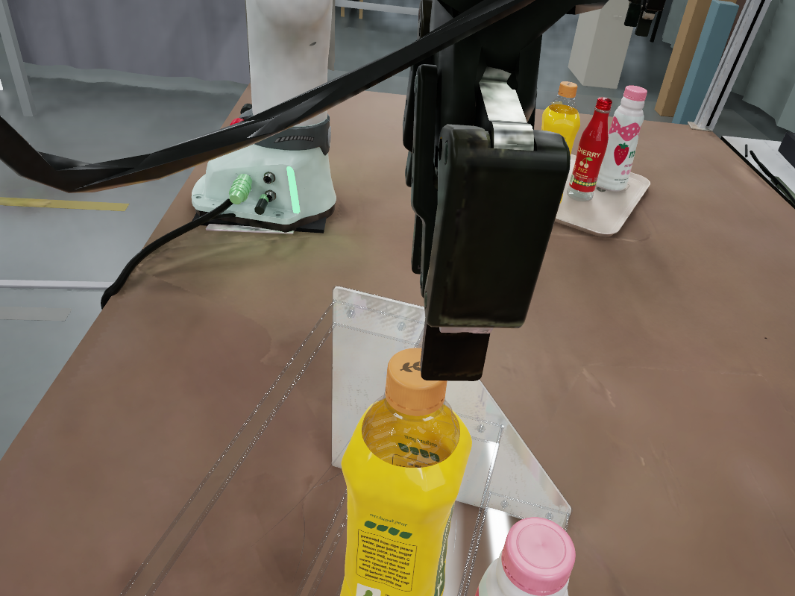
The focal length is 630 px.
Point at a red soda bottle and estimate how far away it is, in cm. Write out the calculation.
Location: (598, 142)
Endpoints: (578, 201), (601, 110)
Span in the image = √((601 − 578)² + (201 − 110)²) = 94 px
True span ≈ 17.0 cm
Depth = focal length × true span / span in the image = 630 × 17.0 / 94 = 113.9 cm
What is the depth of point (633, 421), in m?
0.736
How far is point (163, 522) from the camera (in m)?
0.559
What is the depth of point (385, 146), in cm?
130.4
